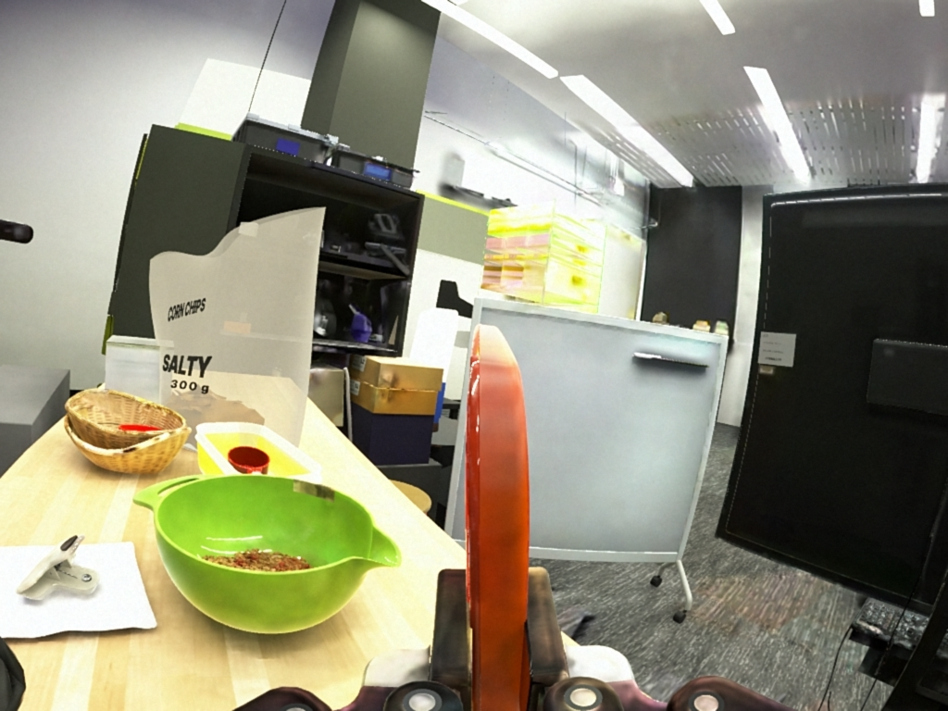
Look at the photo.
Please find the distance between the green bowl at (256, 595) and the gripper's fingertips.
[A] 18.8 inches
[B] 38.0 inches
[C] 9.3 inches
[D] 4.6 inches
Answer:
C
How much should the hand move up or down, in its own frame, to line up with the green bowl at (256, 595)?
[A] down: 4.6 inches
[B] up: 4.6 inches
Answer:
A
